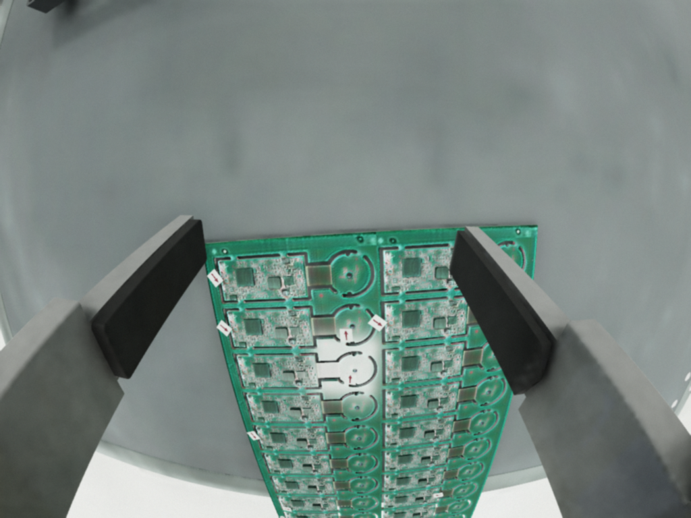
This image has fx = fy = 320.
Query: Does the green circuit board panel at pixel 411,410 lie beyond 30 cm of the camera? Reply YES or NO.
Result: NO.
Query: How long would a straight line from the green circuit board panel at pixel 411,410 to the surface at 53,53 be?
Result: 25.7 cm.
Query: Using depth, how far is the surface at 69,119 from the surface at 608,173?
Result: 25.3 cm.
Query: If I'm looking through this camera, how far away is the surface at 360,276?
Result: 11.9 cm.
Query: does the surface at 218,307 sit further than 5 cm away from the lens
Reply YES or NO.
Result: YES.
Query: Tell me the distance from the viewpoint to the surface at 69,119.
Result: 10.2 cm.
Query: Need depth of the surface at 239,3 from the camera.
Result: 9.4 cm.
